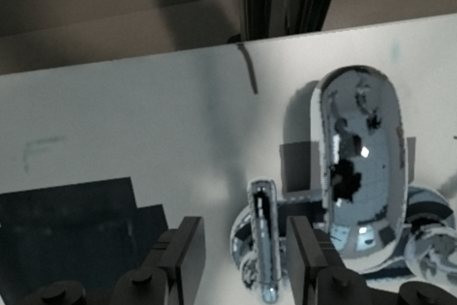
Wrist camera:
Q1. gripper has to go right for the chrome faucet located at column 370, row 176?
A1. Yes

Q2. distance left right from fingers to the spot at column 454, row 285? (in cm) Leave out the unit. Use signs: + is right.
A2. 10

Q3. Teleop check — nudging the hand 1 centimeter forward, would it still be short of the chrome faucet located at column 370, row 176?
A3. Yes

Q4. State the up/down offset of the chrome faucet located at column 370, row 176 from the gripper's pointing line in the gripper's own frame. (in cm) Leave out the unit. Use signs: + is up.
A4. 2

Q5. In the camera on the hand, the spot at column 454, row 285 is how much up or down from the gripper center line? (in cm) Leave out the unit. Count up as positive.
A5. -4

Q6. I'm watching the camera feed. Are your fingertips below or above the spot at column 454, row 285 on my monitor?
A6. Above

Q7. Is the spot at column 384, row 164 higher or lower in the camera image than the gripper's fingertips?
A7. Higher

